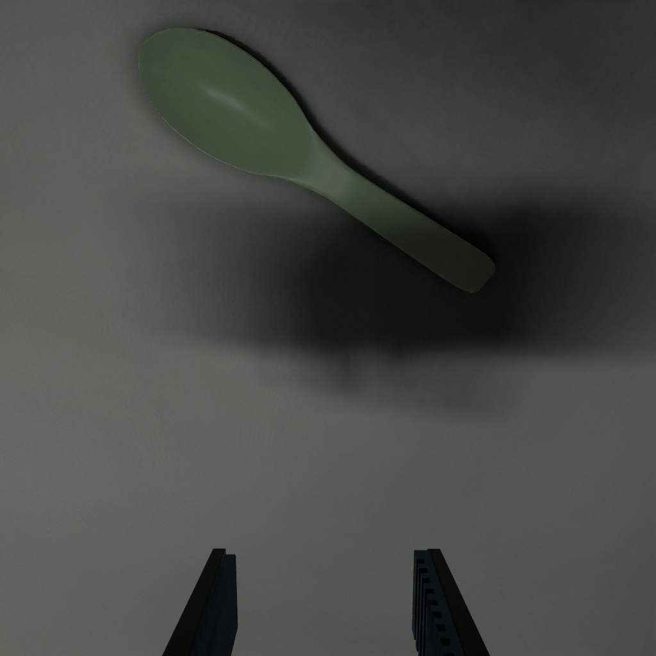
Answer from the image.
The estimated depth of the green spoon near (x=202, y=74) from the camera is 174 mm.
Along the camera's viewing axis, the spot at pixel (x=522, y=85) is 179 mm out.
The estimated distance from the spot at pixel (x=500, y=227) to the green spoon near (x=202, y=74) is 127 mm.
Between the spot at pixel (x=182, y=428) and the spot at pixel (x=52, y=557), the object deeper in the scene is the spot at pixel (x=52, y=557).
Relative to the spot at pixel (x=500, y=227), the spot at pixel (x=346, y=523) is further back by 94 mm.
